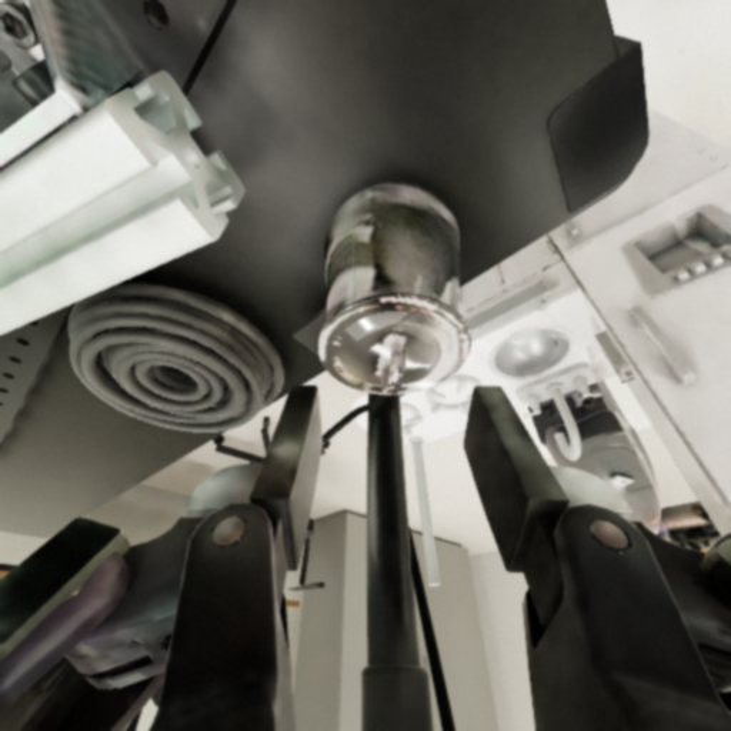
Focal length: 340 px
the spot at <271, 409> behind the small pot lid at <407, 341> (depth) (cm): 158.2
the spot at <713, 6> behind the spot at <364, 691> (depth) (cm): 51.3
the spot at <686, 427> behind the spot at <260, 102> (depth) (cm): 26.3
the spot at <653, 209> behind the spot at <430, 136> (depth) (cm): 41.8
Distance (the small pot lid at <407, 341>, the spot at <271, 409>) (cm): 167.0
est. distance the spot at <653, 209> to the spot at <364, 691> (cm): 73.2
